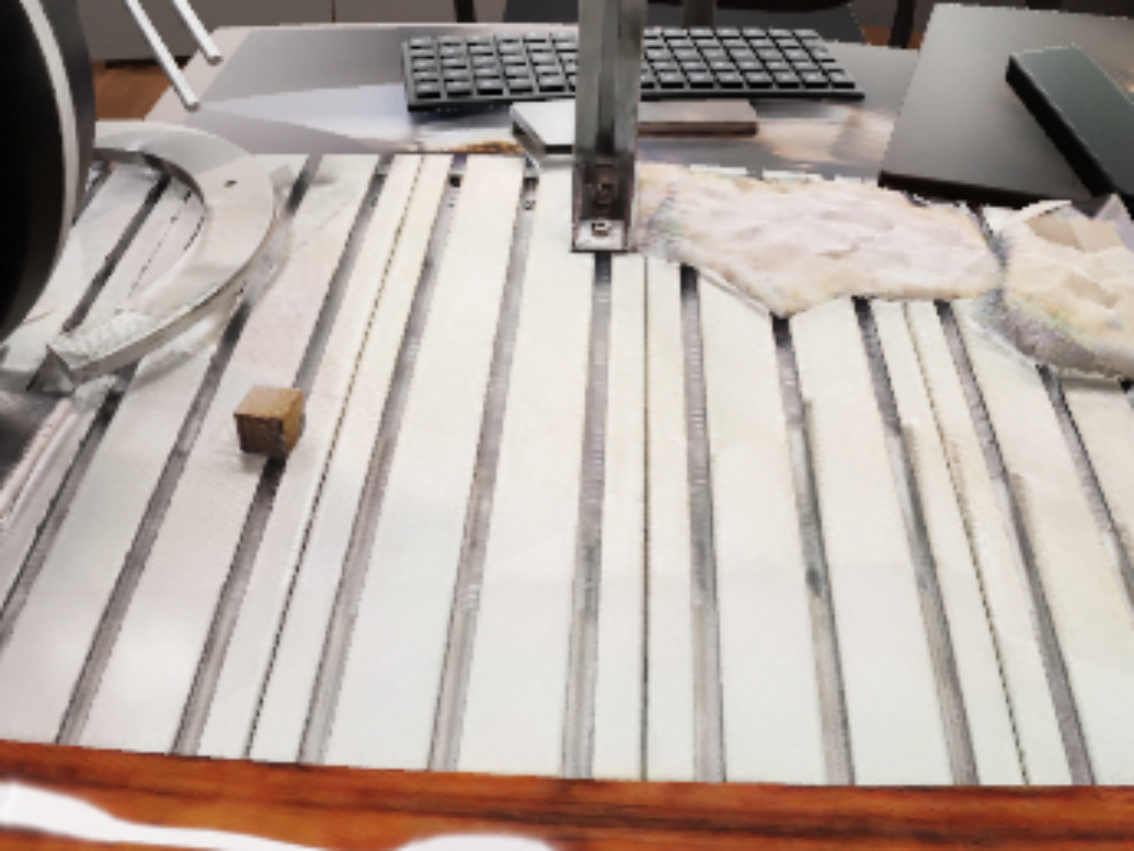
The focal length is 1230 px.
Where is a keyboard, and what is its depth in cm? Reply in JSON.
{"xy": [678, 73], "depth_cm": 71.0}
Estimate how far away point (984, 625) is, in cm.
40.7
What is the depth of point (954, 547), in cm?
43.4
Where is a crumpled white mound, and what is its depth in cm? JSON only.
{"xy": [1069, 317], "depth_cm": 51.8}
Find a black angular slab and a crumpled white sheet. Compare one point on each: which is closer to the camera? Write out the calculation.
Black angular slab: pixel (1073, 90), depth: about 67.0 cm
Crumpled white sheet: pixel (928, 244), depth: about 58.2 cm
Comparison: 58.2 < 67.0
Answer: crumpled white sheet
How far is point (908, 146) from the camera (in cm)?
64.1
